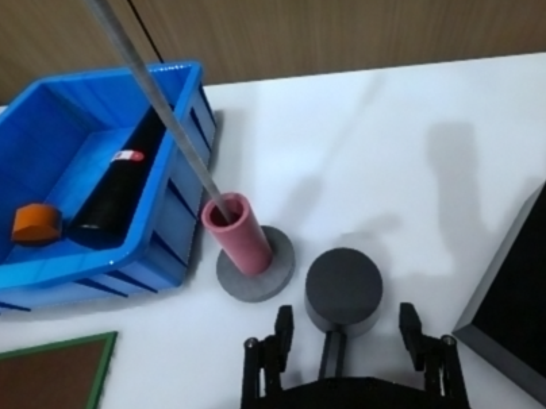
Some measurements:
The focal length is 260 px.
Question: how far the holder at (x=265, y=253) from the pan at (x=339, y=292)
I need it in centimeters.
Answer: About 6.0 cm.

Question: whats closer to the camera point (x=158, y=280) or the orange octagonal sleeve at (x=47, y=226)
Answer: Point (x=158, y=280).

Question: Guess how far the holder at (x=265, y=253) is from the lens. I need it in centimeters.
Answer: About 19.3 cm.

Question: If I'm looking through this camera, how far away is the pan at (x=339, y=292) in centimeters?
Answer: About 16.6 cm.

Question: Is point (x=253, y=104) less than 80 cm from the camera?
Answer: Yes.

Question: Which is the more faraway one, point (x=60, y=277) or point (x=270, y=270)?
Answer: Point (x=270, y=270).

